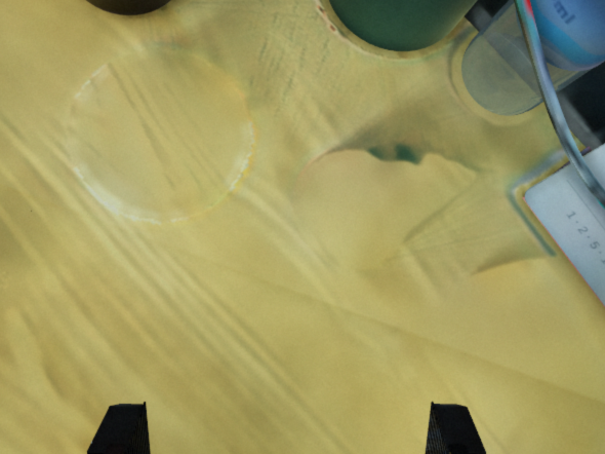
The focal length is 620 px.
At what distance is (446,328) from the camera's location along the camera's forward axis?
0.379 m

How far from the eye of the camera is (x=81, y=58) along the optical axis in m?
0.370

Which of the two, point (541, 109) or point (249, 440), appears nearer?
point (249, 440)

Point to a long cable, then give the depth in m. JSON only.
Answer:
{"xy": [593, 184], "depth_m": 0.355}

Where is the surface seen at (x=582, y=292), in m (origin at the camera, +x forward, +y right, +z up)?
(0.398, 0.180, -0.042)

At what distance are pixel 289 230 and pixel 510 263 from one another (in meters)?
0.142

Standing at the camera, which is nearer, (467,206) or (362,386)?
(362,386)

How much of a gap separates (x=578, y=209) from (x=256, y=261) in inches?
7.83

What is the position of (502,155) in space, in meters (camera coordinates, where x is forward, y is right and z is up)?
(0.405, 0.131, 0.047)

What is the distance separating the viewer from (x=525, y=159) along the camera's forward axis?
40.7cm

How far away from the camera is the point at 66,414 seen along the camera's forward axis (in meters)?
0.336

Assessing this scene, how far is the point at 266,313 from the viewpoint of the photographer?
0.362 m

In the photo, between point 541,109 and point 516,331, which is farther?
point 541,109

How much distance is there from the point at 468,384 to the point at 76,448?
0.741 feet

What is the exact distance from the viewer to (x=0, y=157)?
35.3 centimetres

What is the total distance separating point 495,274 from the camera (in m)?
0.390

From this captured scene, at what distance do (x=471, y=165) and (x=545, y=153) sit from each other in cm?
5.4

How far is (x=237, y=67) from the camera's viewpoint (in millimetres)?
385
